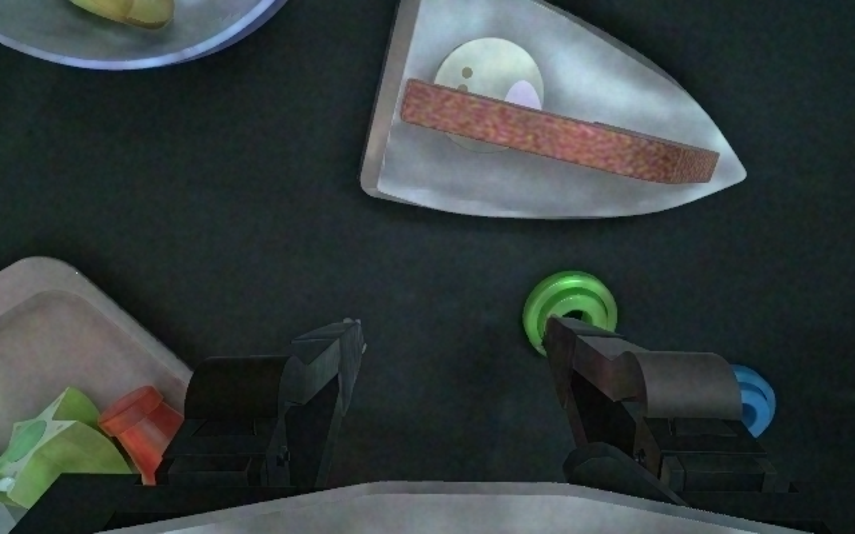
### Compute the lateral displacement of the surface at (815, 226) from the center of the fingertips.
Right by 0.138 m

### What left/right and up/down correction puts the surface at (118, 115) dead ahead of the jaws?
Left by 0.113 m, up by 0.066 m

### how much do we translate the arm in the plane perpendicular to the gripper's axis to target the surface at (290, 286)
Left by 0.059 m, up by 0.004 m

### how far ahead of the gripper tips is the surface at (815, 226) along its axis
~0.047 m

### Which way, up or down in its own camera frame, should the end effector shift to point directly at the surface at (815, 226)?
Up

